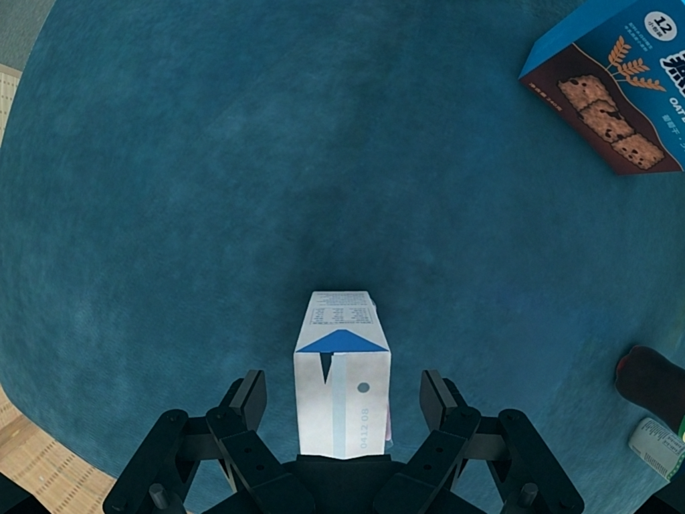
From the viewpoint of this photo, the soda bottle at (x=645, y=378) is 20.2 cm away.
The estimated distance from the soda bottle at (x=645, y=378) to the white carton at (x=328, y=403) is 31.9 cm.
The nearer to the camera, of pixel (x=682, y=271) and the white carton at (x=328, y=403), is the white carton at (x=328, y=403).
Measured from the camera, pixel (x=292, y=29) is 20.5 cm away.
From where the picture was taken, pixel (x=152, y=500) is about 6.5 cm away.
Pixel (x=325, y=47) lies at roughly 20.8 cm from the camera.
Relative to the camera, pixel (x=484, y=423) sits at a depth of 10.8 cm.
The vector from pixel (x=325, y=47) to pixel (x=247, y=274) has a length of 18.1 cm.
